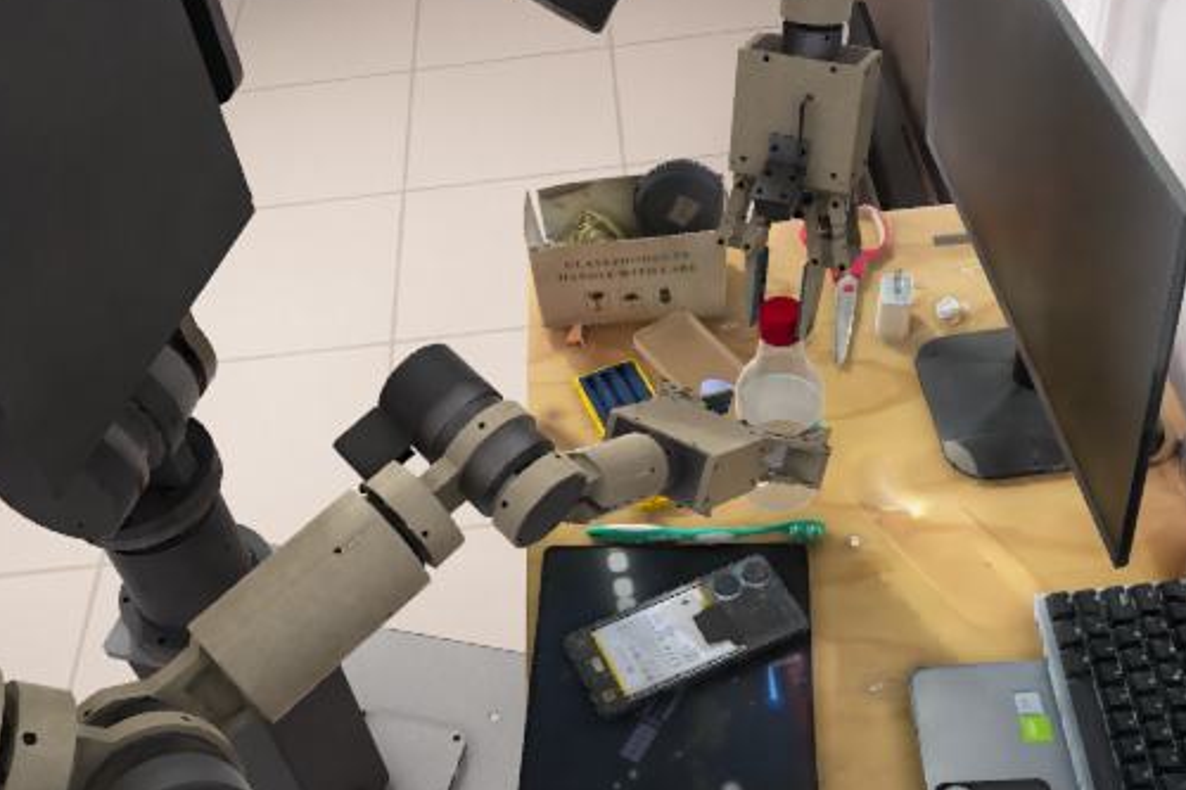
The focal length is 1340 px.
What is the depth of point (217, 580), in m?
1.086
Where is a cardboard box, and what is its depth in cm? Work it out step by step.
Position in the image: (560, 281)
Opposite edges: (620, 175), (630, 322)
Span in pixels = sqrt((630 - 620)^2 + (322 - 175)^2) = 147 px
Physical span ≈ 14.2 cm
Distance from the camera = focal length * physical span / span in pixels = 1340 * 14.2 / 147 = 129.4 cm
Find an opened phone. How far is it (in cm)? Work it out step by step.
Position in the image: (648, 651)
Opposite edges: (581, 680), (787, 588)
Span in pixels = sqrt((787 - 581)^2 + (680 - 588)^2) = 226 px
Physical span ≈ 17.5 cm
Distance from the camera = focal length * physical span / span in pixels = 1340 * 17.5 / 226 = 103.8 cm
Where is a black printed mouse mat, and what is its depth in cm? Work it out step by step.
Position in the image: (686, 767)
Opposite edges: (526, 696), (813, 696)
Span in pixels = 813 - 526 = 287 px
Physical span ≈ 21.3 cm
Distance from the camera = focal length * physical span / span in pixels = 1340 * 21.3 / 287 = 99.4 cm
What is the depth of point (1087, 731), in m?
0.893
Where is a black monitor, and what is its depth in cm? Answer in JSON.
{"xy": [1051, 145], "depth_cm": 88.7}
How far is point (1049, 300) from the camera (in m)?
0.953
